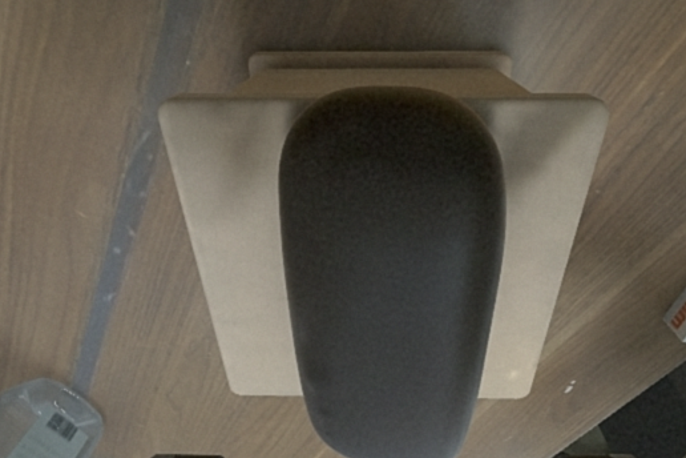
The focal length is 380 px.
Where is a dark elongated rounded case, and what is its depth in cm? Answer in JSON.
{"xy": [426, 284], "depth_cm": 10.5}
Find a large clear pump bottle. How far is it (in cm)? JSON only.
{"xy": [40, 436], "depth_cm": 32.3}
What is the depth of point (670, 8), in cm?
20.9
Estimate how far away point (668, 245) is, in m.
0.280
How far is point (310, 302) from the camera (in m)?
0.117
